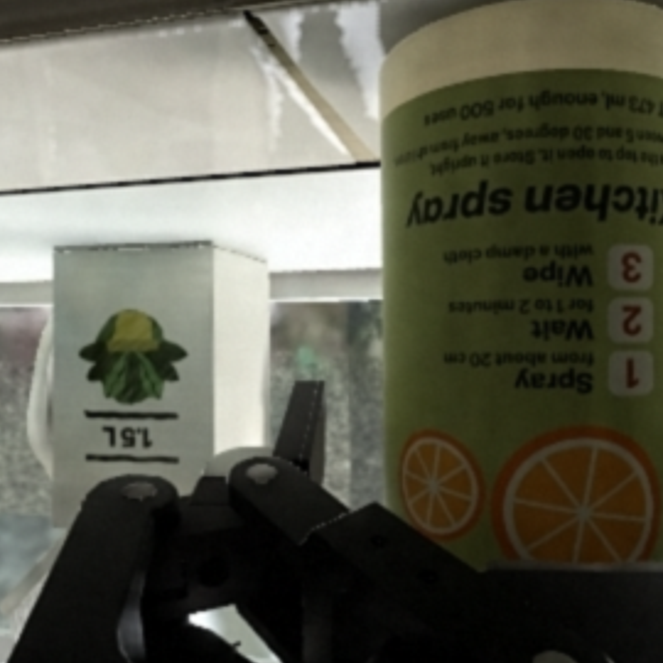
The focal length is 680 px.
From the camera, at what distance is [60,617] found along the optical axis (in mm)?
79

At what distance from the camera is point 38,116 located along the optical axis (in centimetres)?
19.8

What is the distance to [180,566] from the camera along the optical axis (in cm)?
10.5

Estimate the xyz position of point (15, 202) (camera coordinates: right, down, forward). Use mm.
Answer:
(-134, -55, 305)

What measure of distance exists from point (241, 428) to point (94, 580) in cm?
35.7

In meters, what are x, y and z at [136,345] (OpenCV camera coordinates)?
(-0.116, 0.009, 0.419)

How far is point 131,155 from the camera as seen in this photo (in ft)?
0.77

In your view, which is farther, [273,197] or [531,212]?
[273,197]

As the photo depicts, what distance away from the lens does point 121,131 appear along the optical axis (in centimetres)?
20.9

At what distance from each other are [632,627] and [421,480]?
0.06 metres

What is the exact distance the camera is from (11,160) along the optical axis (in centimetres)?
24.3

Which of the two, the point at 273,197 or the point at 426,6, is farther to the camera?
the point at 273,197

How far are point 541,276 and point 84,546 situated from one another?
0.08 m

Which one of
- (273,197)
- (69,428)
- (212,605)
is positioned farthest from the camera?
(69,428)

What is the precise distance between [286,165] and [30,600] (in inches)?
14.20

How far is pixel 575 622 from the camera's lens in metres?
0.08

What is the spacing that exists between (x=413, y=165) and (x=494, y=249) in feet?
0.08

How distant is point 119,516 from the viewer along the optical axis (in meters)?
0.10

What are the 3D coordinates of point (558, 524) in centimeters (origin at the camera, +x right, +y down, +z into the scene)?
(4.0, 3.4, 11.7)

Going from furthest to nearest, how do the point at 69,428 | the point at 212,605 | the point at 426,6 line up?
the point at 69,428 → the point at 426,6 → the point at 212,605

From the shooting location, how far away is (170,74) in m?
0.17

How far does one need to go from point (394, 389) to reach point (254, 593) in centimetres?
5.0
